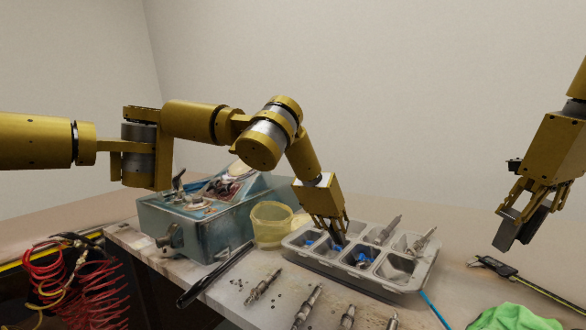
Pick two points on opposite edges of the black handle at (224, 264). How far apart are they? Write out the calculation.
Actual size ≈ 25.3 cm
Edge pixels: (177, 306), (253, 239)
Size in pixels = √((253 - 177)² + (306 - 239)²) = 101 px
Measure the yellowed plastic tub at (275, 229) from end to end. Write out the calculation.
Actual size ≈ 14.9 cm
Edge pixels: (271, 200), (271, 250)
Size in pixels = 250 - 200 = 50 px
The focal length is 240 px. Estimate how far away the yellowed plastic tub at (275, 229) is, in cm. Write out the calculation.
Distance = focal length · actual size / size in pixels = 240 · 14.9 / 50 = 71.5 cm
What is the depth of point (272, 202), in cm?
75.1
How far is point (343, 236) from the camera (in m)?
0.60
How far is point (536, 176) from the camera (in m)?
0.34
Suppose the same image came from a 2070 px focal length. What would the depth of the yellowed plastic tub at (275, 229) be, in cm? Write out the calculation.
Distance = focal length · actual size / size in pixels = 2070 · 14.9 / 50 = 616.9 cm
